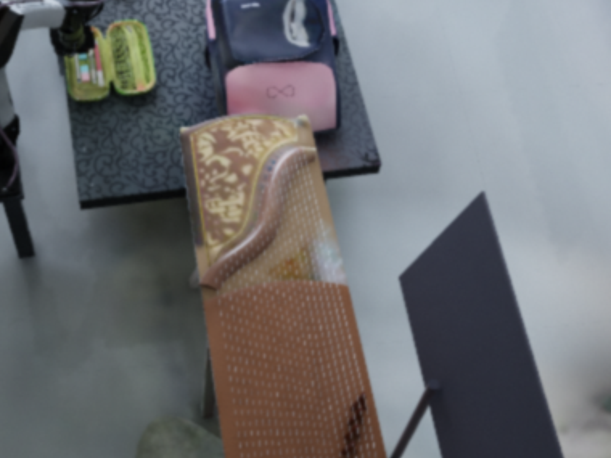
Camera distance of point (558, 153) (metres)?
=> 3.2
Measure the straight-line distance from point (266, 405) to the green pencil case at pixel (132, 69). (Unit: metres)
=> 1.0
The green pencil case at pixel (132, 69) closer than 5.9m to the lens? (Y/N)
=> Y.
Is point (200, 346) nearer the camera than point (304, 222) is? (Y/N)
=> N.
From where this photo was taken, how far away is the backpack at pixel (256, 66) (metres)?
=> 2.5
